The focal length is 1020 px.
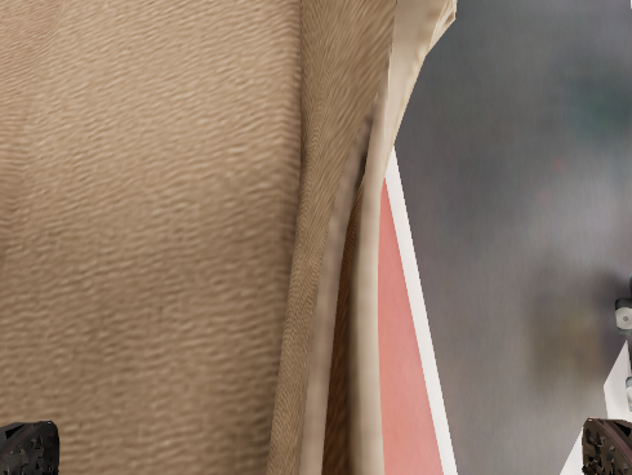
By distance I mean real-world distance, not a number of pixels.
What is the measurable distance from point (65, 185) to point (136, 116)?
0.079ft

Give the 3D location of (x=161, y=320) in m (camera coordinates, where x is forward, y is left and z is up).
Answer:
(0.218, 0.032, -0.018)

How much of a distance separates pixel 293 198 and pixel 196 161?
0.093 feet

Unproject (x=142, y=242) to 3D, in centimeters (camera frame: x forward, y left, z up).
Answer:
(23.0, 3.9, -0.1)

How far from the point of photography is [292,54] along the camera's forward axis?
240 millimetres

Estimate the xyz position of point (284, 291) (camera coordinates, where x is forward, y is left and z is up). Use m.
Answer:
(0.207, 0.006, -0.011)

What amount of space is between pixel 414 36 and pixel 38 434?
0.069 m

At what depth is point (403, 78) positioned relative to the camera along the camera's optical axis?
135 mm

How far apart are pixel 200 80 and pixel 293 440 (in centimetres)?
14.1

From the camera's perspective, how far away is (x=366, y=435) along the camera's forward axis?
0.351 ft

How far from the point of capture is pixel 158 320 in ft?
0.716

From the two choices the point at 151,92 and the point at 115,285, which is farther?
the point at 151,92

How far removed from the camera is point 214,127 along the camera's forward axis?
23.8 cm

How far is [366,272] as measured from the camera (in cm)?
11.8

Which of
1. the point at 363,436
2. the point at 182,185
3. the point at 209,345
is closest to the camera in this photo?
the point at 363,436

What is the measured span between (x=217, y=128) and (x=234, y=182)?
0.019 m

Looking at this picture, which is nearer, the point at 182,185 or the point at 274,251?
the point at 274,251

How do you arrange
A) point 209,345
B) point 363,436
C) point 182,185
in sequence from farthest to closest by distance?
point 182,185
point 209,345
point 363,436

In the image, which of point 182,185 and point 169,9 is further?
point 169,9

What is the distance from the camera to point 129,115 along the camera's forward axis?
0.256 metres

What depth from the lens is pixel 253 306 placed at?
20.8 centimetres

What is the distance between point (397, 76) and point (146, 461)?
0.346 feet

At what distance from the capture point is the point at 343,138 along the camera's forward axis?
0.534 feet
